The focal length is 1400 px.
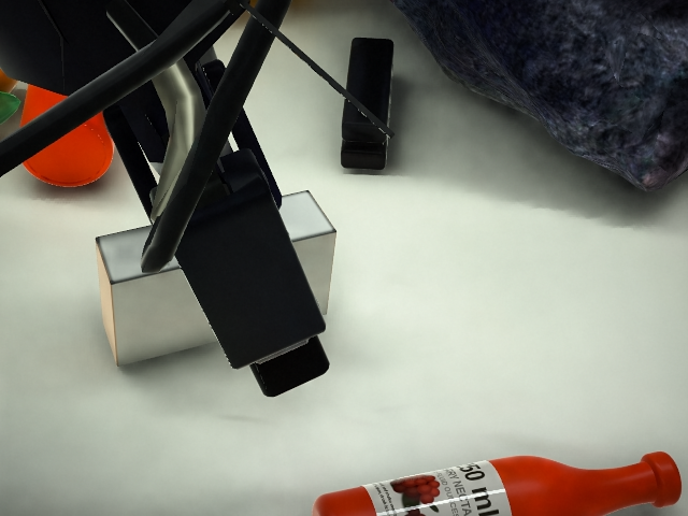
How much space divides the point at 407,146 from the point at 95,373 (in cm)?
17.0

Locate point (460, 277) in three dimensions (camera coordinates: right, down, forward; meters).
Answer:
(0.043, 0.007, 0.514)

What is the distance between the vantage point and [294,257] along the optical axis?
0.341 m

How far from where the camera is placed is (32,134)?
21.8 cm

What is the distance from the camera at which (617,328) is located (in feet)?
1.627

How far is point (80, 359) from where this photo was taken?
1.573 ft

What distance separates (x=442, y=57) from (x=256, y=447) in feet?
0.701

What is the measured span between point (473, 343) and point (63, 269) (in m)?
0.152

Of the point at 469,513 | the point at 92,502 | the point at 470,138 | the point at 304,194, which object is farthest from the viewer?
the point at 470,138

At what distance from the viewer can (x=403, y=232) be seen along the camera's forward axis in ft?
1.746

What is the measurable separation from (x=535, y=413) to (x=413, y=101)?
0.179m

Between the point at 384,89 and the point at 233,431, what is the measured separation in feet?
0.574

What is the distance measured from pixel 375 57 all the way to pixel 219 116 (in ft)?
1.200

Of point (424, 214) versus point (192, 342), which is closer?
point (192, 342)

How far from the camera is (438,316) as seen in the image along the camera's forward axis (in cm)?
49.9

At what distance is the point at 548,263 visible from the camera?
52.1 cm

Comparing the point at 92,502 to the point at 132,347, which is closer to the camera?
the point at 92,502

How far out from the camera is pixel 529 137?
578mm

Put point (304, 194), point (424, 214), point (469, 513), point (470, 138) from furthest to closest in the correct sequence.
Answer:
point (470, 138) → point (424, 214) → point (304, 194) → point (469, 513)

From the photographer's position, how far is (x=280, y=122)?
0.583 metres

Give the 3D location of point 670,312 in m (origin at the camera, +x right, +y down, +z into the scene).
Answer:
(0.117, 0.019, 0.503)

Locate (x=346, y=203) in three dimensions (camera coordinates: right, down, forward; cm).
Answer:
(0.1, -2.1, 54.4)

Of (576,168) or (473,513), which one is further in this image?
(576,168)
